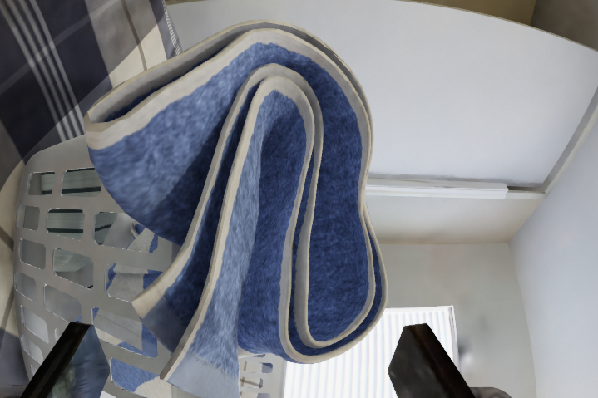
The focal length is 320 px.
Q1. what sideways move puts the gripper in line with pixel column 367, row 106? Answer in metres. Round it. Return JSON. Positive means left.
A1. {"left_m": -0.06}

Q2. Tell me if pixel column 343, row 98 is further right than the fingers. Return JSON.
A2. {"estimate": true}

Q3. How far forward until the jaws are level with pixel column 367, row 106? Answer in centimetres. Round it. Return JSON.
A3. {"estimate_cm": 8}

